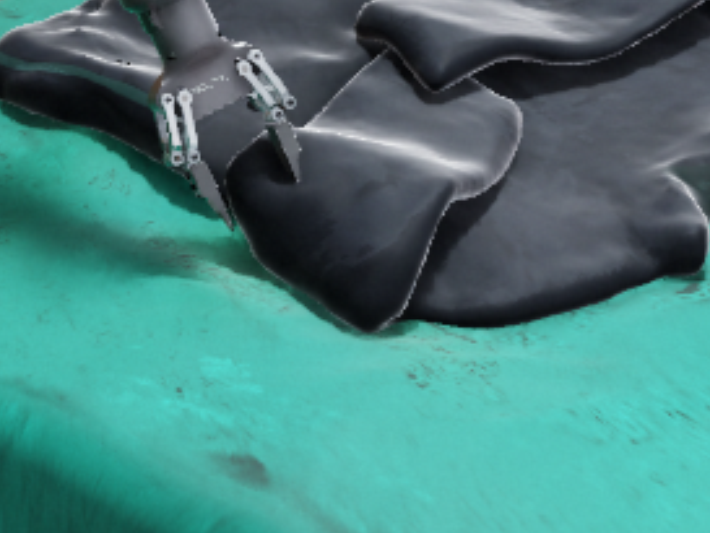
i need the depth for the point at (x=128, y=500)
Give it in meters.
2.29 meters
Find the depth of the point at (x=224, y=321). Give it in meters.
2.43 meters
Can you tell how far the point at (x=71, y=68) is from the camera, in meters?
2.63 meters
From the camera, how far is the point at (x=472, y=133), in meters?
2.59 meters
